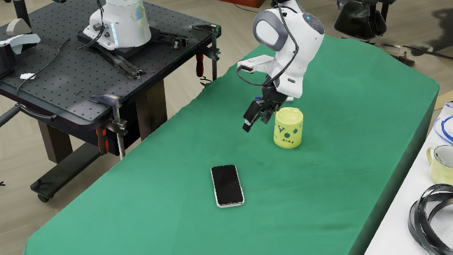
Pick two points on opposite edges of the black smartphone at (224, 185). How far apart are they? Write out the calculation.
True size ~ 7.2 cm
Endpoints: (214, 188), (239, 183)
Size in pixels = sqrt((239 - 214)**2 + (188 - 183)**2) = 25 px
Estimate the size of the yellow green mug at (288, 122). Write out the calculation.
True size ~ 12.6 cm
Endpoints: (286, 148), (290, 107)
Size in pixels = sqrt((290 - 286)**2 + (148 - 107)**2) = 41 px
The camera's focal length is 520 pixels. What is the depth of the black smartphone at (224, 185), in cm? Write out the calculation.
Depth = focal length * true size / size in pixels = 520 * 7.2 / 25 = 149.8 cm
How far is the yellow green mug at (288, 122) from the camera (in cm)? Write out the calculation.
Depth = focal length * true size / size in pixels = 520 * 12.6 / 41 = 159.8 cm
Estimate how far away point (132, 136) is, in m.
1.910
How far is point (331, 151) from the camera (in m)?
1.589
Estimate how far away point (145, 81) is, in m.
1.594
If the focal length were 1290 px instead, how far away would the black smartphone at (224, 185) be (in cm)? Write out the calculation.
Depth = focal length * true size / size in pixels = 1290 * 7.2 / 25 = 371.5 cm
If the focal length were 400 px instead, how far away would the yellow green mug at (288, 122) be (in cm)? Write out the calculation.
Depth = focal length * true size / size in pixels = 400 * 12.6 / 41 = 122.9 cm
